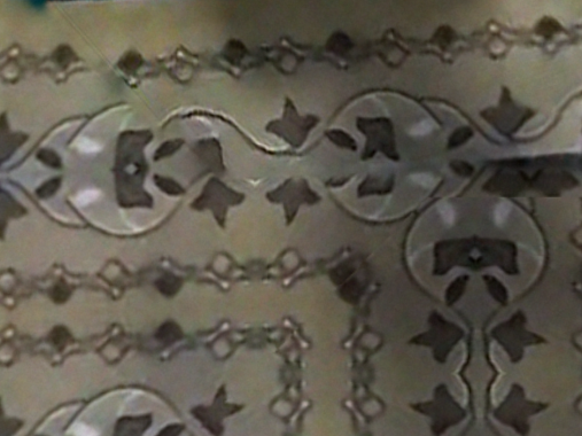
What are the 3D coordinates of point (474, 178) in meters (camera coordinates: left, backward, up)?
(-0.080, -1.454, 0.017)

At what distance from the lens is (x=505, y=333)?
143.1 centimetres

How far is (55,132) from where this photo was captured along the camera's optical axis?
4.787 feet

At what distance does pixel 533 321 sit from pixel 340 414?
93mm

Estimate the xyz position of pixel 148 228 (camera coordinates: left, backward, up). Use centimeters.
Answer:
(6.2, -144.5, -0.5)

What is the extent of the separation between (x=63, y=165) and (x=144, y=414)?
0.389 ft

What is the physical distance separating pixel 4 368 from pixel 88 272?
56 millimetres

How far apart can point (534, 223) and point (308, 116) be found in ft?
0.360

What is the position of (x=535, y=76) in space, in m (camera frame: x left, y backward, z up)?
(-0.108, -1.471, 0.062)

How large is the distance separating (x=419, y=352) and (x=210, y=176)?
121mm

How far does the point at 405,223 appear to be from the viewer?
1447mm

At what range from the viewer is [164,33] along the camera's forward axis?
1476 mm

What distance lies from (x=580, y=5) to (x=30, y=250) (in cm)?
26.8

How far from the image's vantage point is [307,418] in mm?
1417

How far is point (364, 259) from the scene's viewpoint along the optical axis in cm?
144.1

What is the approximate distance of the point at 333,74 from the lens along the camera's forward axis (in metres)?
1.470

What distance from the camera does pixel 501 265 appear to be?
144.1 cm

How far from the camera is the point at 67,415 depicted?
1416 millimetres
